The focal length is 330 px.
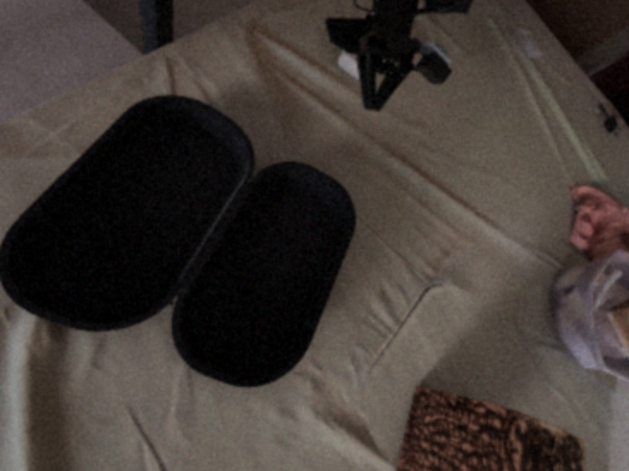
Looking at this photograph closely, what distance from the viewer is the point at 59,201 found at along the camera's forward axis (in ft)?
1.39

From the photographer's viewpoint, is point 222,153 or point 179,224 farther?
point 222,153

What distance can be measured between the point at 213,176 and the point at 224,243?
0.10 metres

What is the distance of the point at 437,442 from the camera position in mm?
481

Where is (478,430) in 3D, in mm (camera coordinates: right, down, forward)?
(214, 239, 428)

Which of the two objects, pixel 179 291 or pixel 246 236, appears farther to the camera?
pixel 246 236

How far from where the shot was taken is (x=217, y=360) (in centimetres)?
46.3

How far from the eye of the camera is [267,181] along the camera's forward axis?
518 millimetres

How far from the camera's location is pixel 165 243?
18.64 inches

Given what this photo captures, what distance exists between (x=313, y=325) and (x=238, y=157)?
272mm

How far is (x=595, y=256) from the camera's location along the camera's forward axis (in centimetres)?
78.4

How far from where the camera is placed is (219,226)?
45.5cm

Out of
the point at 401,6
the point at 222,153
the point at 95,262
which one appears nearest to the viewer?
the point at 401,6

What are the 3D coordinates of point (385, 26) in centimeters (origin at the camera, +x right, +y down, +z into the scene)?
(9.9, -28.9, 39.7)

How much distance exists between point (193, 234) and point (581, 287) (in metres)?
0.75

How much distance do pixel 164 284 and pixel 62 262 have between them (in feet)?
0.34

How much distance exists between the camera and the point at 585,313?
609 mm
